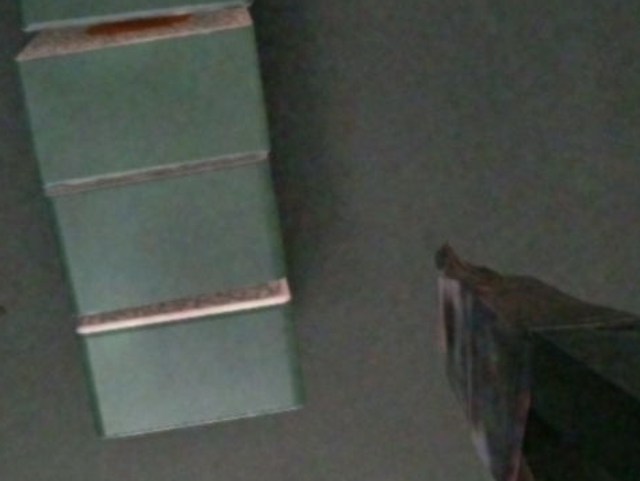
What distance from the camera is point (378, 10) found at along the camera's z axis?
0.22 meters

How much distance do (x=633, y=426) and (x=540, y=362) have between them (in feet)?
0.07

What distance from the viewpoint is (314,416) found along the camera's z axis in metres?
0.25

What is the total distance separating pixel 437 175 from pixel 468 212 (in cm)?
1.0

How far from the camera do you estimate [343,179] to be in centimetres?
23.0

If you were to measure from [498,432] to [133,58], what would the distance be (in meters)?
0.08

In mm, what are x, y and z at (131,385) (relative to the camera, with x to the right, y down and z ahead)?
(-32, 24, 197)

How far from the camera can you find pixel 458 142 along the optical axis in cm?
23.0

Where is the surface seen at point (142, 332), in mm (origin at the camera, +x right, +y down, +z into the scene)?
(-29, 15, 194)

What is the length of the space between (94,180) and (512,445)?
90 mm

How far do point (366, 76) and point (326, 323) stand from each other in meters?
0.05

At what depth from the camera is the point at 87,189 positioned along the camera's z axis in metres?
0.19

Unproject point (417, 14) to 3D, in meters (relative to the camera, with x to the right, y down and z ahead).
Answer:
(0.018, -0.042, 0.222)

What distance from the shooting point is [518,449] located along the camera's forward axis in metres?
0.13

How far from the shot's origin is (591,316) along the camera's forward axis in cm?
12.9

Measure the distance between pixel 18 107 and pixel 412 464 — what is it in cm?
11.0

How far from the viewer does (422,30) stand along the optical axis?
0.22 m

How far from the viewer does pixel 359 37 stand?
222mm
